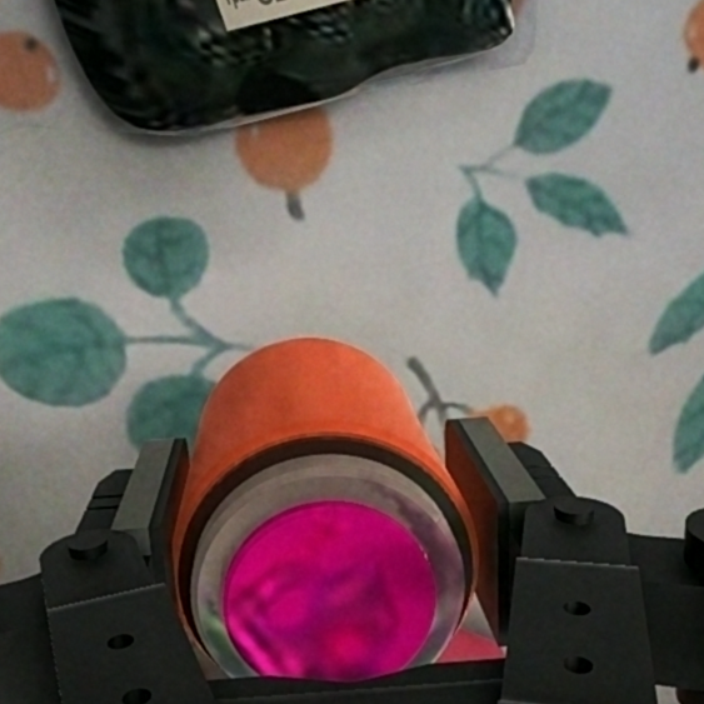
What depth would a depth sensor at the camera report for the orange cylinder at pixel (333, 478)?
121 millimetres
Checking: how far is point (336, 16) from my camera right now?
209 millimetres
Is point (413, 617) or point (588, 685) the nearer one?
point (588, 685)
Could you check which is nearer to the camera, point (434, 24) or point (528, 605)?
point (528, 605)
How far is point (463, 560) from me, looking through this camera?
132 millimetres
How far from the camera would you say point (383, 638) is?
125 millimetres
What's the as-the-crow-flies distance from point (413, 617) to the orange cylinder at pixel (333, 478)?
22 millimetres
